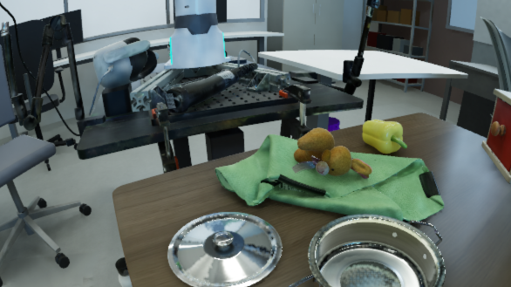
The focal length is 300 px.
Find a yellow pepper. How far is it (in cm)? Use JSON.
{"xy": [380, 133], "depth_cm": 40.5}
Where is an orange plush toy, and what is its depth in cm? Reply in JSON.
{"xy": [336, 164], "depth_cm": 31.0}
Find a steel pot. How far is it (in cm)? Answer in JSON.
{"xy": [368, 251], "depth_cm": 24.5}
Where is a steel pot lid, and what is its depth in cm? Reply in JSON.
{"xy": [212, 246], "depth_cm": 23.9}
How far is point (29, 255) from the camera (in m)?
1.018
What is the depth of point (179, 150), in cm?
137.3
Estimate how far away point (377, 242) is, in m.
0.249
